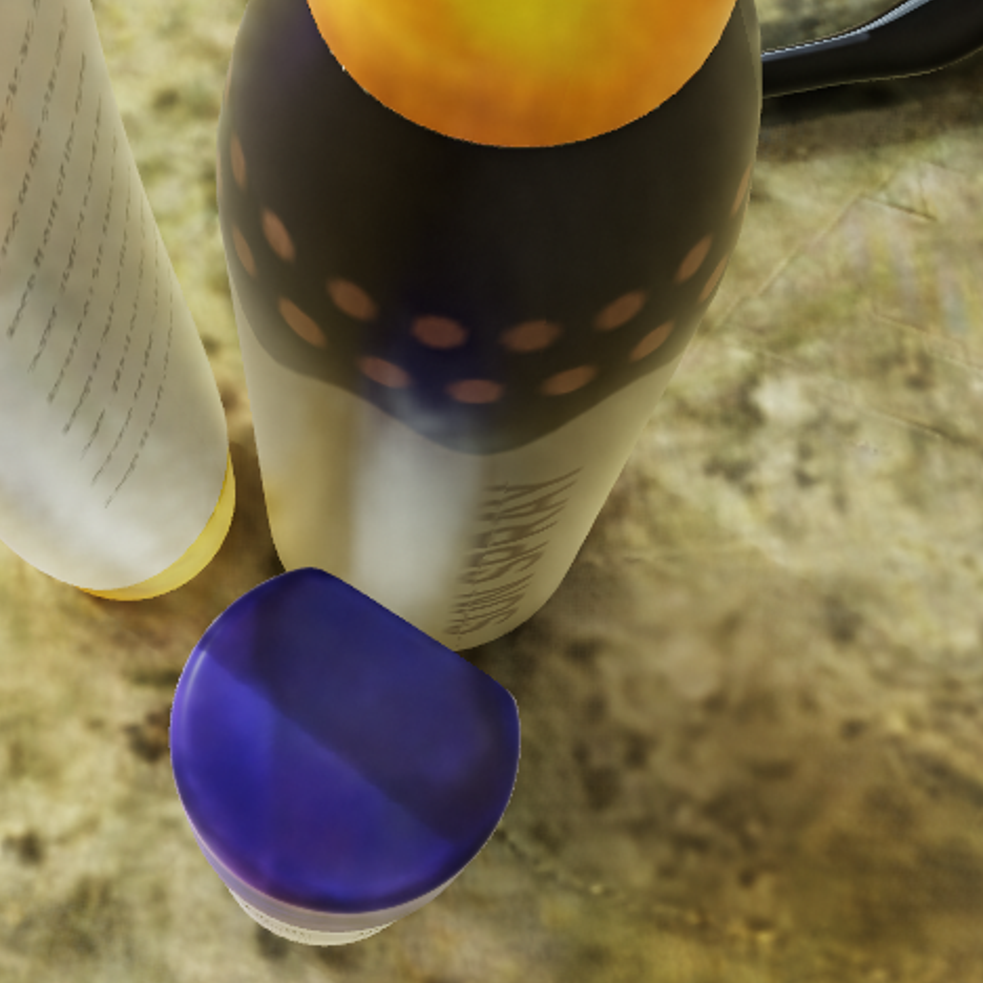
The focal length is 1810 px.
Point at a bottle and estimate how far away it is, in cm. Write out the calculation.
Pixel: (494, 364)
Endpoints: (216, 134), (753, 168)
Size in pixels = sqrt((753 - 216)^2 + (168 - 134)^2) = 538 px
Physical size: about 4.7 cm
Distance = focal length * physical size / size in pixels = 1810 * 4.7 / 538 = 15.8 cm
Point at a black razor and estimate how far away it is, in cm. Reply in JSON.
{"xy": [956, 17], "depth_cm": 31.5}
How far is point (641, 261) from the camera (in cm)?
15.3
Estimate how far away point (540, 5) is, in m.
0.120
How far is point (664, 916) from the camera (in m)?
0.286
